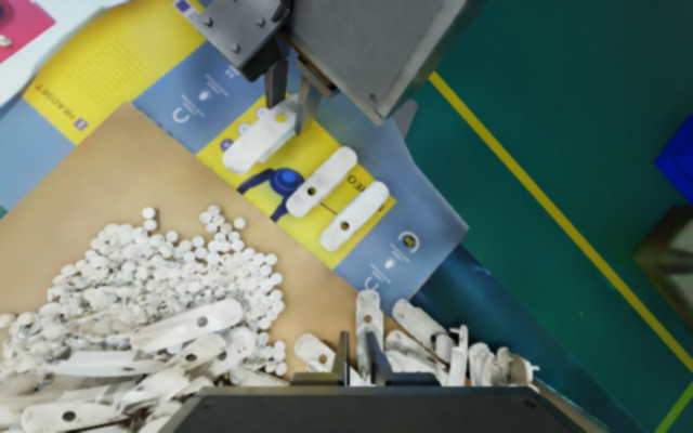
What's the sideways correction so the jaws line up with point (573, 382)? A rough figure will do.
27 cm to the right
What move do the gripper fingers need, in their own frame, to reach point (250, 99)? A rough figure will do.
11 cm to the left / 23 cm up / 4 cm forward
How far across, left or right, is point (87, 198) from the jaws? A rough figure will do.
25 cm to the left
